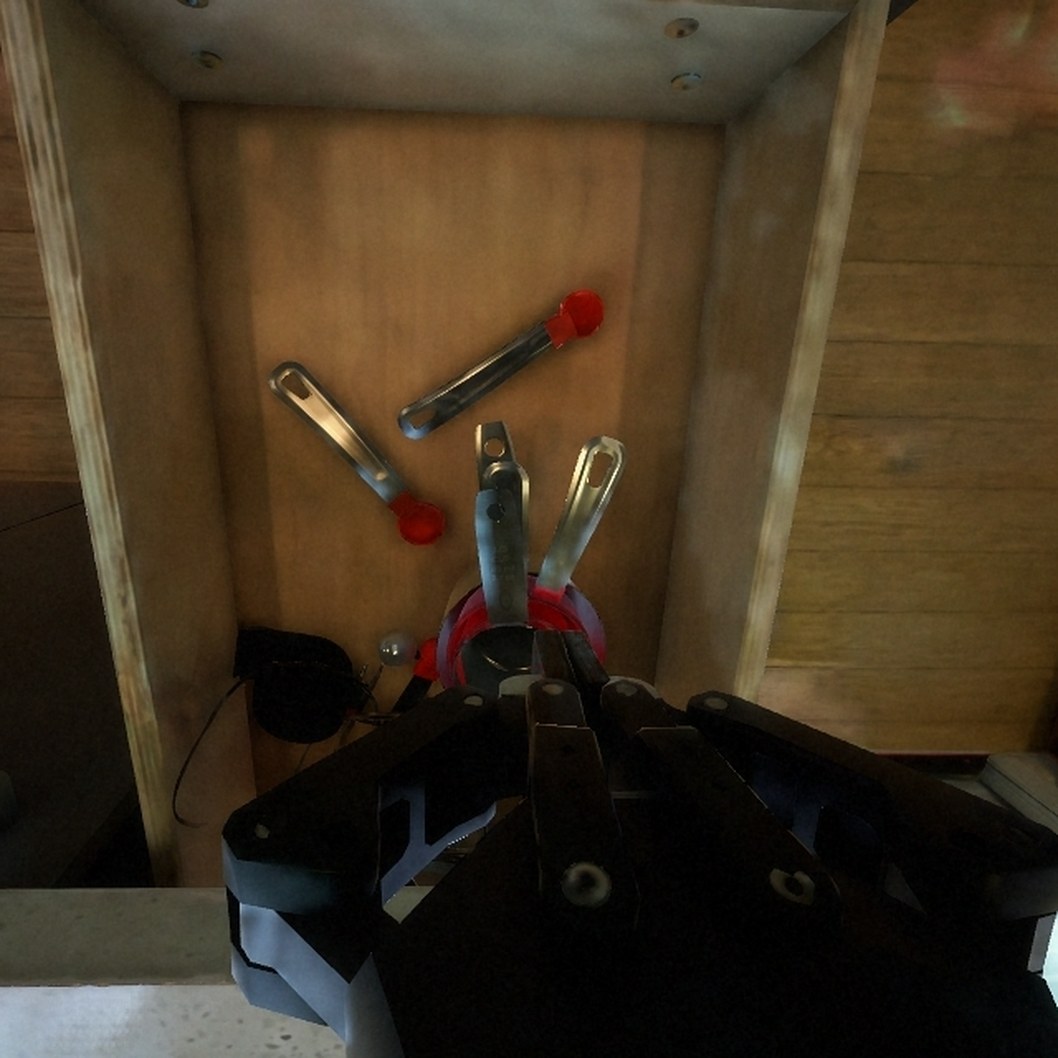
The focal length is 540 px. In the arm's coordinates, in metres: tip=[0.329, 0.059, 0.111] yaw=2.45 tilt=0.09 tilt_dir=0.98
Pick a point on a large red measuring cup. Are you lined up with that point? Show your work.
Large red measuring cup: pixel (579, 528)
Where the gripper would land: (527, 565)
Offset right in the picture: about 0.023 m
Offset up in the picture: about 0.018 m
Picture right, in the arm's axes = (cos(yaw), sin(yaw)) = (cos(2.45), sin(2.45)) = (-0.770, 0.638)
Picture up, in the arm's axes = (-sin(yaw), cos(yaw)) = (-0.638, -0.770)
Move = offset right * picture right + offset up * picture up = 0.023 * (-0.770, 0.638) + 0.018 * (-0.638, -0.770) = (-0.029, 0.001) m
New position = tip + move = (0.329, 0.059) + (-0.029, 0.001) = (0.300, 0.060) m
Length of the move = sqrt((-0.029)^2 + 0.001^2) = 0.029 m
Lined up (within 0.02 m)? 0.029 >= 0.02, so no
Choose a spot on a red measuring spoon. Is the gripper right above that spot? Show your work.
Red measuring spoon: pixel (448, 397)
Where the gripper would land: (527, 565)
Offset right in the picture: about -0.038 m
Offset up in the picture: about 0.071 m
Picture right, in the arm's axes = (cos(yaw), sin(yaw)) = (cos(2.45), sin(2.45)) = (-0.770, 0.638)
Picture up, in the arm's axes = (-sin(yaw), cos(yaw)) = (-0.638, -0.770)
Move = offset right * picture right + offset up * picture up = -0.038 * (-0.770, 0.638) + 0.071 * (-0.638, -0.770) = (-0.016, -0.079) m
New position = tip + move = (0.329, 0.059) + (-0.016, -0.079) = (0.313, -0.020) m
Length of the move = sqrt((-0.016)^2 + (-0.079)^2) = 0.081 m
Lined up (within 0.02 m)? 0.081 >= 0.02, so no
